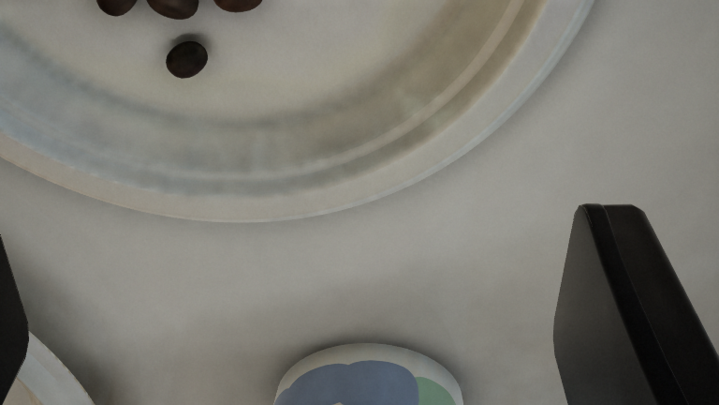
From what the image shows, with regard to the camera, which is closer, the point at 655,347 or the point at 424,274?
the point at 655,347

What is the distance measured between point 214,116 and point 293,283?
0.06 meters

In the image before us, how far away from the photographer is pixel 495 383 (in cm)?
24.7

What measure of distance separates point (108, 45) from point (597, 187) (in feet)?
0.39

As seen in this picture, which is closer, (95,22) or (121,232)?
(95,22)

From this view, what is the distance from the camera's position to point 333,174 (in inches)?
6.79

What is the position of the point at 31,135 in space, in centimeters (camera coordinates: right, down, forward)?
(-7.1, -1.5, 17.0)

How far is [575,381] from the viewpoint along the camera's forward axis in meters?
0.09

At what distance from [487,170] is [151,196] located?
80 mm

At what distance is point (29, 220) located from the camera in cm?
20.8

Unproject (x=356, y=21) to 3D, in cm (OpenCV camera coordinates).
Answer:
(-0.1, -3.8, 16.3)

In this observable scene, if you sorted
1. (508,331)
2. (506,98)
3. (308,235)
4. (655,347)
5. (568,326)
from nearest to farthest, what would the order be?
1. (655,347)
2. (568,326)
3. (506,98)
4. (308,235)
5. (508,331)

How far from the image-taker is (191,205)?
0.586 feet

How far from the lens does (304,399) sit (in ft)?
0.74

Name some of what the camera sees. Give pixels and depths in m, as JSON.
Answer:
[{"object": "bean", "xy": [190, 56], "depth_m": 0.164}]

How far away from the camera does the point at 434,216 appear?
0.658ft

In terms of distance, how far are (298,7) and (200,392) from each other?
14.6 centimetres

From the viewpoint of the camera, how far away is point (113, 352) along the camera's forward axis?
9.64 inches
